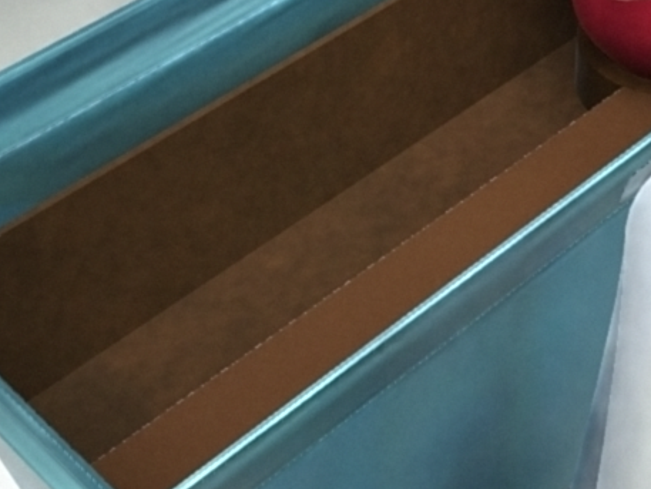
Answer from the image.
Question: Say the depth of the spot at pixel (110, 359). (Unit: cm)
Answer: 27.9

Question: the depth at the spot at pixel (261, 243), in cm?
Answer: 29.8

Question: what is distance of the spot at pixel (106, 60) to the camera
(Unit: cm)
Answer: 26.0

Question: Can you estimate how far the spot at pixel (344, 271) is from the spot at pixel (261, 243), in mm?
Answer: 21

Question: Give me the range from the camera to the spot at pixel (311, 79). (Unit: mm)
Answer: 288

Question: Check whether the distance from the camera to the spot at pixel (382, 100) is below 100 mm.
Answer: No

